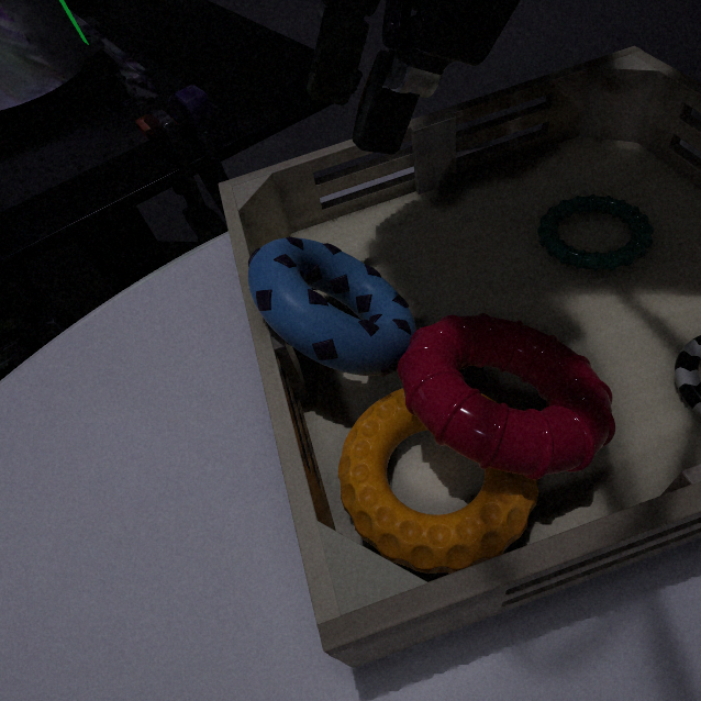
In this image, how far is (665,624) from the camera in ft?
0.62

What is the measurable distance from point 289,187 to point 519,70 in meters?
1.30

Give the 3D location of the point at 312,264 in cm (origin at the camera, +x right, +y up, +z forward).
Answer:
(-2.0, 4.6, 26.6)

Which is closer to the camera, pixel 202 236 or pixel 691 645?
pixel 691 645

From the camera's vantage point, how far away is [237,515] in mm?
244

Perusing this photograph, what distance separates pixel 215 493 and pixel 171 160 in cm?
34.1

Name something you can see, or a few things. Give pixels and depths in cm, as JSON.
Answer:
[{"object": "small dark green ring", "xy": [548, 224], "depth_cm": 30.6}, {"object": "big red ring", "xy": [547, 445], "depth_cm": 18.4}, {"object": "big blue ring", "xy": [323, 267], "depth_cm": 27.2}]

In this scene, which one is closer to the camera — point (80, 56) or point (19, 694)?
point (19, 694)

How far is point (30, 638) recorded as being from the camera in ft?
0.74

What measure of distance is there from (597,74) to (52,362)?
41.4cm

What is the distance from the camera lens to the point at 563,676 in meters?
0.18

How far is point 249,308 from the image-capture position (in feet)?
0.83

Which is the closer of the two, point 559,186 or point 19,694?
point 19,694

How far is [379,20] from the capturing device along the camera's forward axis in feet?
4.34

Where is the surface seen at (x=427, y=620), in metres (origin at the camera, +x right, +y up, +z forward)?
(0.026, -0.090, 0.165)

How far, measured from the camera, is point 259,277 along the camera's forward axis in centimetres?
22.9

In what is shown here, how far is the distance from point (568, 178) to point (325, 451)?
0.836 ft

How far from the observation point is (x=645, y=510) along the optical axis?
16.3 centimetres
